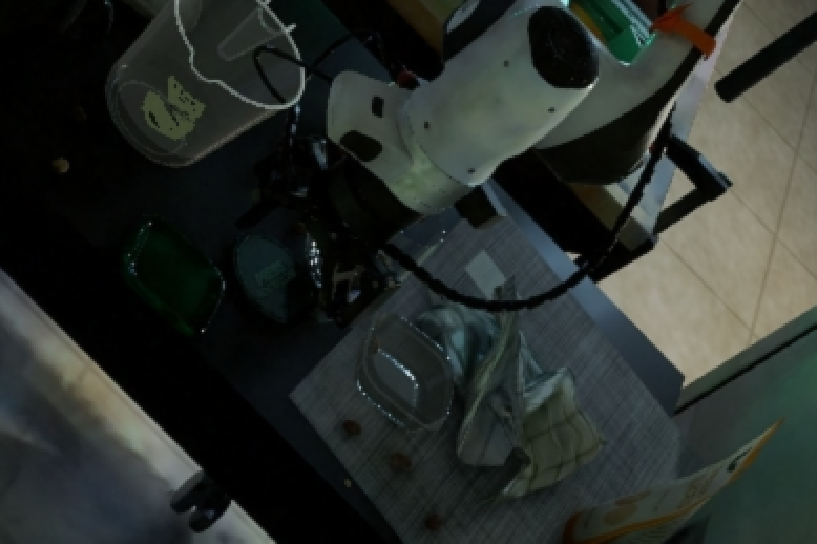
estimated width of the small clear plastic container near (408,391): 0.09 m
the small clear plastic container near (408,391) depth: 1.95 m
